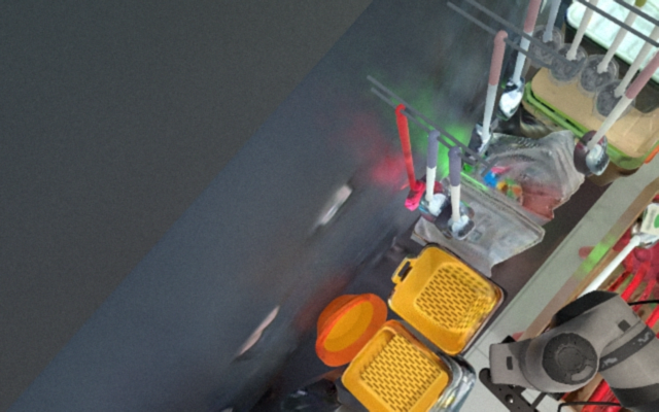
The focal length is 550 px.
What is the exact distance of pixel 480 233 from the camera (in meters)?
1.551

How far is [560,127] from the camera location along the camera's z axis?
5.190ft

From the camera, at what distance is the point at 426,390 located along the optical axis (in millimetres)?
1465

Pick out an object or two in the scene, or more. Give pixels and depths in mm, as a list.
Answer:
- hanging brush (477, 141): 1235 mm
- yellow basket (422, 376): 1476 mm

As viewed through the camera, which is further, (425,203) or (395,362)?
(395,362)

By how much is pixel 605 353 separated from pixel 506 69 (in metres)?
0.792

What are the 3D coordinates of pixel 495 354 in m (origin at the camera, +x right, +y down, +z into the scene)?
(0.275, 0.246, 0.904)

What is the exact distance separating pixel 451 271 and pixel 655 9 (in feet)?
2.611

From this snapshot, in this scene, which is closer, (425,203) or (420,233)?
(425,203)

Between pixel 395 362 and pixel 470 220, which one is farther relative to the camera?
pixel 395 362

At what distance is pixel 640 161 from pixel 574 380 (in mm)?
928

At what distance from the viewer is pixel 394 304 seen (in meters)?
1.416

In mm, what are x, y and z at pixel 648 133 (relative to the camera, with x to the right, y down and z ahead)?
(831, -189, 1428)

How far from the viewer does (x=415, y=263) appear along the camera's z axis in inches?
55.41

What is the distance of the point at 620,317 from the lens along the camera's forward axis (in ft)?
2.557

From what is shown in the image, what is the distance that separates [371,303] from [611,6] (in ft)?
3.350

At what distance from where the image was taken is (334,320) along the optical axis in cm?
155.1

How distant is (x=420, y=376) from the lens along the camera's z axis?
4.845ft
